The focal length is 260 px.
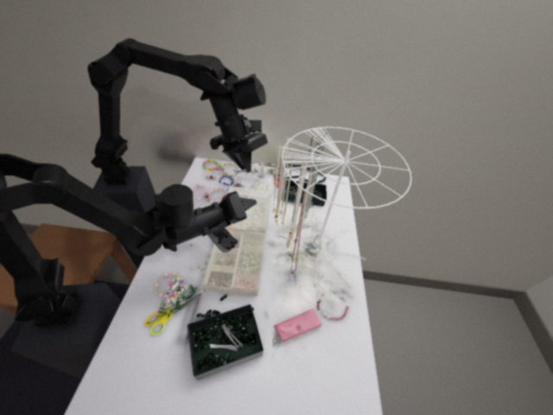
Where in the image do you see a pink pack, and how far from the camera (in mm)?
(300, 324), 597 mm

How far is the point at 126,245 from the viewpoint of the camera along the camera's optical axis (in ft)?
1.593

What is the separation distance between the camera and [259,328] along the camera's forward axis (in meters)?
0.603

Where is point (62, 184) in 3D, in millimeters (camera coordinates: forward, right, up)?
(371, -303, 32)

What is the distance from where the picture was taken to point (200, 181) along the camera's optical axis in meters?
0.920

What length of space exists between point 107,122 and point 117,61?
19.3 cm

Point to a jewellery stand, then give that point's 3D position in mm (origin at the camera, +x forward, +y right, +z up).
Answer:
[314,247], at (745, 107, -114)

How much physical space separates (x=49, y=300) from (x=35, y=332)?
150 mm

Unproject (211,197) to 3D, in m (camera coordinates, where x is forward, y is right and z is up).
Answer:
(0.873, -0.218, 0.033)

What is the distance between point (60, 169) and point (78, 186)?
1.22 inches

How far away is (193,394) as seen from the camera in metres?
0.511

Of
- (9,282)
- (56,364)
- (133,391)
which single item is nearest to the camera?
(133,391)

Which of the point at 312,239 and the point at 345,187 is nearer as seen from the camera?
the point at 312,239

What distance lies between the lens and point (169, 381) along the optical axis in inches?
20.59

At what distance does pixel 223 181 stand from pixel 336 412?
0.713 meters

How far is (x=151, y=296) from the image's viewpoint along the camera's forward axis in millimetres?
636

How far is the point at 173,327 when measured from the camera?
0.592 metres

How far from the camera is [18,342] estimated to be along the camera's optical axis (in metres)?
0.551

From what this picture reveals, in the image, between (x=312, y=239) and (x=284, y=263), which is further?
(x=312, y=239)
